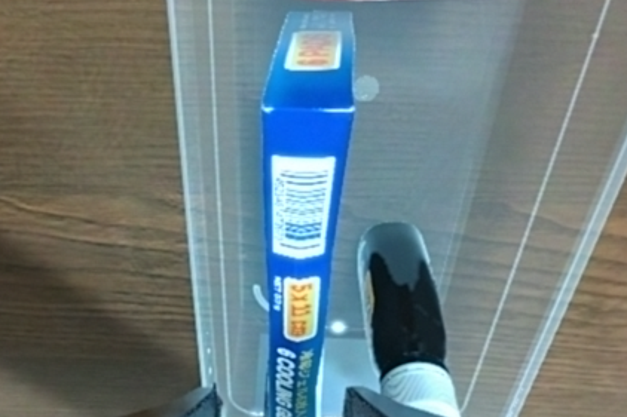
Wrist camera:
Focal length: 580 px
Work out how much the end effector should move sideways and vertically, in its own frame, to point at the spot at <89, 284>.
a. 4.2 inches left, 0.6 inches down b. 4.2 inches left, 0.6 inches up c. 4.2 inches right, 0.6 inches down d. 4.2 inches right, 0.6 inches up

a

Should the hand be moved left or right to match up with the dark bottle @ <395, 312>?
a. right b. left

a

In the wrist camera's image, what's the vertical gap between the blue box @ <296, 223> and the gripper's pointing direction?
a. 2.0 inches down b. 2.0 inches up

b

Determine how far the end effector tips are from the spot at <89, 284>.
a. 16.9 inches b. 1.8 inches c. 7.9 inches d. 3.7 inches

c

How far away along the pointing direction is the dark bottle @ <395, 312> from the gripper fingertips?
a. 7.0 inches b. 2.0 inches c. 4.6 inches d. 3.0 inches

d

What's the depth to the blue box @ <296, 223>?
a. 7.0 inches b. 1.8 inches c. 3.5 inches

a

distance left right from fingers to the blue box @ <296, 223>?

0.2 inches right

